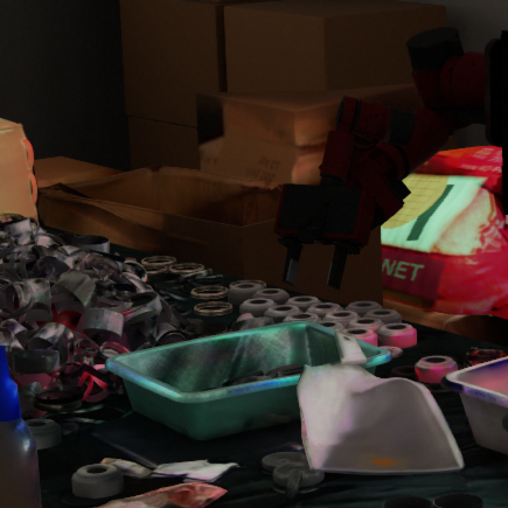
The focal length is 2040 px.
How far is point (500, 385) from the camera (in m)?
2.973
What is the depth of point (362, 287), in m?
4.477
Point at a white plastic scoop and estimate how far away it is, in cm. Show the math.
Pixel: (363, 415)
Edges: (298, 402), (436, 402)
Span in the image = 436 - 298 = 138 px
True span ≈ 20.1 cm
Depth = focal length · true span / span in the image = 2040 · 20.1 / 138 = 297.1 cm
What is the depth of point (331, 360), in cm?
323.3
